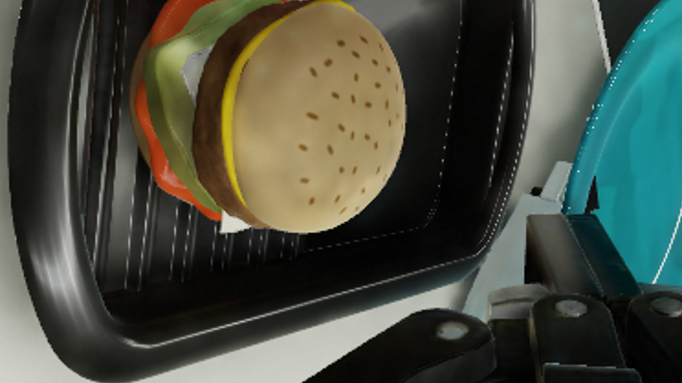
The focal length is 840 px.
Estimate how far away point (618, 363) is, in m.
0.11
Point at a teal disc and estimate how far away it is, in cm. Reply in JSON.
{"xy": [651, 156], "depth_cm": 20.9}
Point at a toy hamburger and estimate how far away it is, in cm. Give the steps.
Position in the image: (296, 87)
Edge pixels: (128, 103), (404, 103)
Size in pixels = 404 - 128 = 276 px
True size ≈ 7.7 cm
Distance from the camera = focal length * true size / size in pixels = 840 * 7.7 / 276 = 23.4 cm
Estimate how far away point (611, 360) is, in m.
0.11
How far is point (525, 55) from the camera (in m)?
0.38
